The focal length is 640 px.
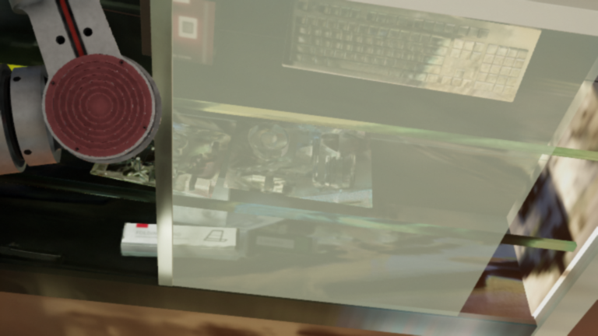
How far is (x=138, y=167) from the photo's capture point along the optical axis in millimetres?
1301

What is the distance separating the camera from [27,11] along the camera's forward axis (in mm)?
537

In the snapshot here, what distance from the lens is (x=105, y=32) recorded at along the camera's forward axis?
1.808 feet

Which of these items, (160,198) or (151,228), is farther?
(151,228)

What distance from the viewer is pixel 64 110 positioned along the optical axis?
0.55 meters

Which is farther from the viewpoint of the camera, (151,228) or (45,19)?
(151,228)

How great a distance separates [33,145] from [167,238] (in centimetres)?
74.7

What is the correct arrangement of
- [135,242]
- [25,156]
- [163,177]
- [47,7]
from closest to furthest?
[47,7]
[25,156]
[163,177]
[135,242]

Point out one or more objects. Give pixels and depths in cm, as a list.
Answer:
- sliding glass door [309, 177]: 116.6 cm
- long dark bar [41, 256]: 141.5 cm

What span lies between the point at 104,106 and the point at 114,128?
20mm

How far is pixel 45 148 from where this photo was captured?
58.0cm

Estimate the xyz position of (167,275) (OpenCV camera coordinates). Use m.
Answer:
(-0.286, 0.234, 1.395)

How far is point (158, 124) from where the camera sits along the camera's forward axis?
2.044 ft

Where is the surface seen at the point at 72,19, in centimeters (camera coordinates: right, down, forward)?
(-19.6, -12.9, 55.6)

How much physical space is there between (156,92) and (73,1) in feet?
0.38

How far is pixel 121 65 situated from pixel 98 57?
0.02 m

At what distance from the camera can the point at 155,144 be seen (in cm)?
111.7

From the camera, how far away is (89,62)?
549mm
